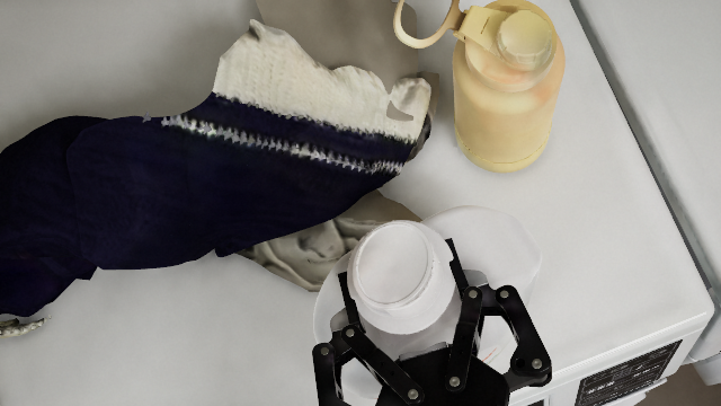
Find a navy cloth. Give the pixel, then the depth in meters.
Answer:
(128, 204), 0.860 meters

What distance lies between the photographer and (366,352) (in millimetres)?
582

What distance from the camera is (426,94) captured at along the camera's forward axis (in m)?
0.904

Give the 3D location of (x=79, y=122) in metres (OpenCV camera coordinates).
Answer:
(-0.274, -0.079, 0.936)

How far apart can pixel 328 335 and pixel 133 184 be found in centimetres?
27.3

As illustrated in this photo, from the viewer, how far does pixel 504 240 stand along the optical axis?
655mm

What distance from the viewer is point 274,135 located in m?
0.850

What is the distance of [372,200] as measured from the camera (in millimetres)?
911

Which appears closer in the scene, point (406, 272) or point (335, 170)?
point (406, 272)

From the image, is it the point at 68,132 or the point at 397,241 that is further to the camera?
the point at 68,132

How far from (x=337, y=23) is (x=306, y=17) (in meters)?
0.031

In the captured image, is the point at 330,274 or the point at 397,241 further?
the point at 330,274

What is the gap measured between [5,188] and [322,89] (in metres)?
0.307

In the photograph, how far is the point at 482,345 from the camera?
704mm

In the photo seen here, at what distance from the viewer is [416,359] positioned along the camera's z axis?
1.892 feet

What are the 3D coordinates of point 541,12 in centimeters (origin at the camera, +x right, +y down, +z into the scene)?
(13.9, -14.6, 73.6)

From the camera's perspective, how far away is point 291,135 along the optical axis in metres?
0.856

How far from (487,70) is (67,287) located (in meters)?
0.499
